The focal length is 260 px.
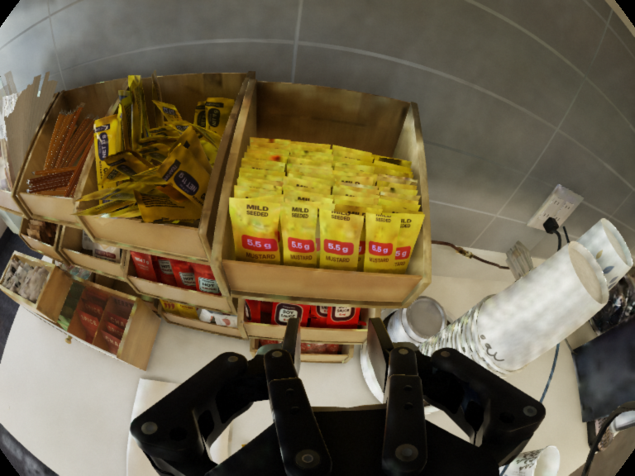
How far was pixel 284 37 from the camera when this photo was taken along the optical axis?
23.4cm

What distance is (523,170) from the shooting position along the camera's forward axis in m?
0.336

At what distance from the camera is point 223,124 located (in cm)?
23.9

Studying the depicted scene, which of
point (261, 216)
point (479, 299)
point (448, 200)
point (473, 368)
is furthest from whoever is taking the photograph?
point (479, 299)

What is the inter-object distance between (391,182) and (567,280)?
0.160m

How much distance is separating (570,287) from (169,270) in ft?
1.386

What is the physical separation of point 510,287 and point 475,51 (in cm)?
26.8

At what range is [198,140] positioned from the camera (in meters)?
0.177

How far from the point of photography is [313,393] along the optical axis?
1.286 ft

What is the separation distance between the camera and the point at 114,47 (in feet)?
0.702

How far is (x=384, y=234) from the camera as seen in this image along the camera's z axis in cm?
19.2

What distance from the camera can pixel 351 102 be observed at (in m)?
0.227

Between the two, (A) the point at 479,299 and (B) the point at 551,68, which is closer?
(B) the point at 551,68

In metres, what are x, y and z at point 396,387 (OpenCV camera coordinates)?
(0.027, 0.050, 0.076)

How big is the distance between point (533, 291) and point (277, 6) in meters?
0.363

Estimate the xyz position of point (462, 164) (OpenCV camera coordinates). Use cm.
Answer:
(22.2, -11.3, 34.9)

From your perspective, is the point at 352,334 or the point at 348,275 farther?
the point at 352,334

